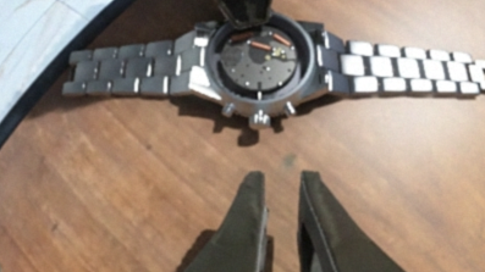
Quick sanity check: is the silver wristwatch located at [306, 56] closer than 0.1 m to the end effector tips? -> yes
